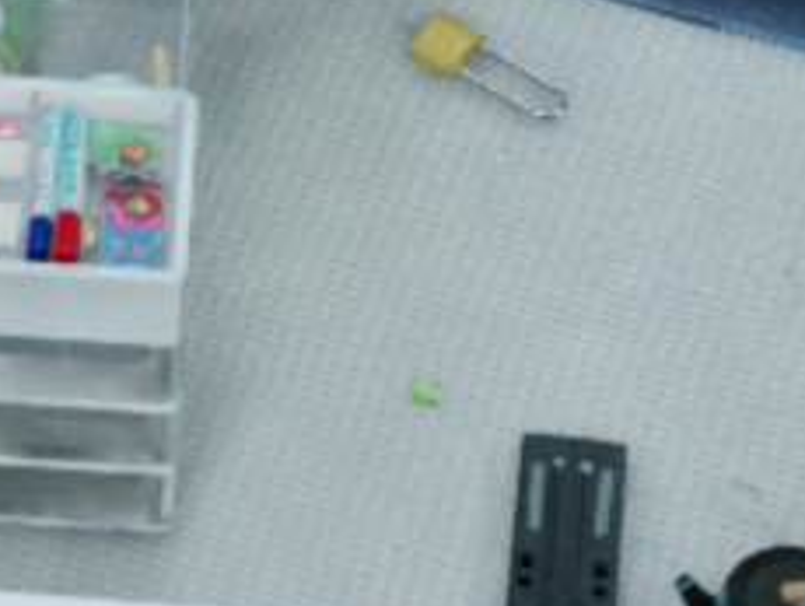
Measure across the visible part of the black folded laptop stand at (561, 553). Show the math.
Real size ~ 6.1 cm
Edge pixels: (511, 550), (618, 558)
Apparent size = sqrt((618 - 511)**2 + (558 - 550)**2) = 107 px
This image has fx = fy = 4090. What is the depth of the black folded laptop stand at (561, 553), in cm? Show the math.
Depth = focal length * real size / apparent size = 4090 * 6.1 / 107 = 233.2 cm
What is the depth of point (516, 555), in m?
2.33
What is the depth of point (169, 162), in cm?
228.6
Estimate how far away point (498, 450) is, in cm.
239.3
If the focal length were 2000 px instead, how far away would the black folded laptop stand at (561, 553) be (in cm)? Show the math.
Depth = focal length * real size / apparent size = 2000 * 6.1 / 107 = 114.0 cm
